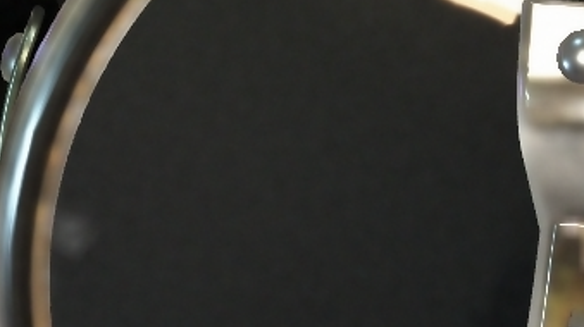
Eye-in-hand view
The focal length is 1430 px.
Q: 500 mm: is pixel (x=577, y=11) farther than that from the camera?
A: Nope
Q: Is pixel (x=564, y=169) less than 500 mm from the camera?
A: Yep
Q: How far away from the viewer does pixel (x=572, y=52) sit? Reply in plain English.
A: Estimated at 218 mm.
Q: Pixel (x=550, y=117) and pixel (x=564, y=169): distance? Reply in plain English.
A: Roughly 12 mm in a straight line.
Q: What's the camera depth reading for pixel (x=61, y=135)? Reply in plain English.
A: Approximately 226 mm.
Q: What depth does the camera see pixel (x=550, y=117) at? Reply in plain English.
A: The camera is 217 mm from pixel (x=550, y=117).
